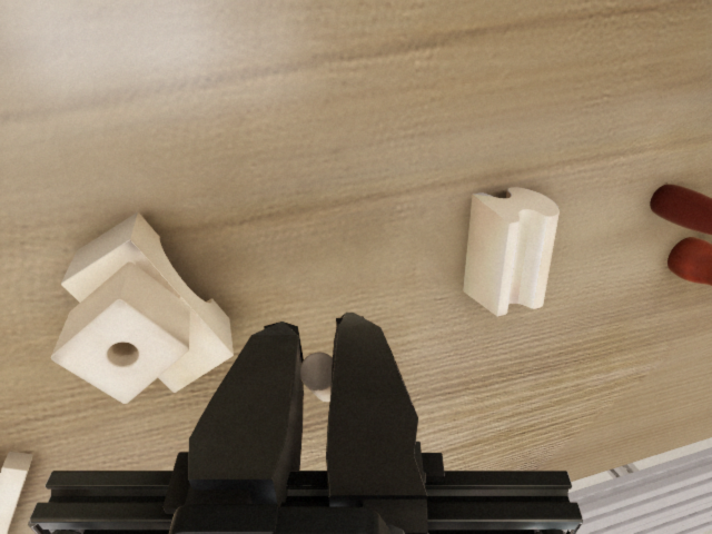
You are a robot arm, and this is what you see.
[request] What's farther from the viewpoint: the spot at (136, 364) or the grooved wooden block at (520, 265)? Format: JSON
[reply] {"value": "grooved wooden block at (520, 265)"}
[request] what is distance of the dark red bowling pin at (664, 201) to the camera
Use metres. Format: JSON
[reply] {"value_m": 0.269}
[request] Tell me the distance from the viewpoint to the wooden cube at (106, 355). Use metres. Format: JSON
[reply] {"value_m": 0.168}
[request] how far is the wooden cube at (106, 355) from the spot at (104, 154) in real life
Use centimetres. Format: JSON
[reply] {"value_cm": 7.9}
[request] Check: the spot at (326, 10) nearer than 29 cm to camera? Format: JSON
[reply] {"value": true}
